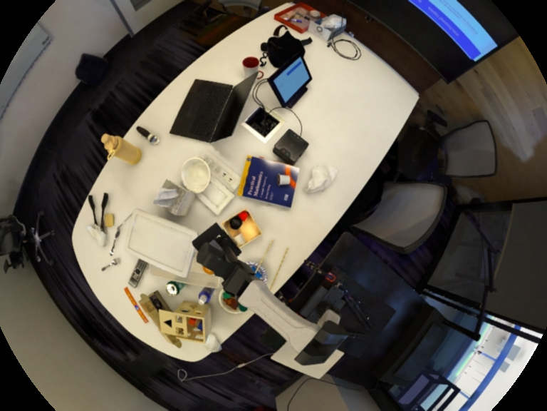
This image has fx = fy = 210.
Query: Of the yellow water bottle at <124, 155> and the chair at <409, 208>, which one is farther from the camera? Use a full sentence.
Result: Ranking the chair at <409, 208> and the yellow water bottle at <124, 155> by depth, the farther comes out as the chair.
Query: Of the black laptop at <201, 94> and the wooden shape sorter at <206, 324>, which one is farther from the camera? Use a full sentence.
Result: Ranking the wooden shape sorter at <206, 324> and the black laptop at <201, 94> by depth, the farther comes out as the black laptop.
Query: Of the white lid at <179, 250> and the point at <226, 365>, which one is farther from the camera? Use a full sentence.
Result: Ranking the point at <226, 365> and the white lid at <179, 250> by depth, the farther comes out as the point at <226, 365>.
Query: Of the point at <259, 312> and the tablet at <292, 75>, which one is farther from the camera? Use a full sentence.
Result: Ranking the tablet at <292, 75> and the point at <259, 312> by depth, the farther comes out as the tablet at <292, 75>.
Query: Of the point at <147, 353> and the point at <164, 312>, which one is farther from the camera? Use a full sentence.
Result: Ranking the point at <164, 312> and the point at <147, 353> by depth, the farther comes out as the point at <147, 353>.
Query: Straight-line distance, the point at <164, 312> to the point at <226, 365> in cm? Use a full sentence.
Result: The distance from the point at <164, 312> to the point at <226, 365> is 137.2 cm.
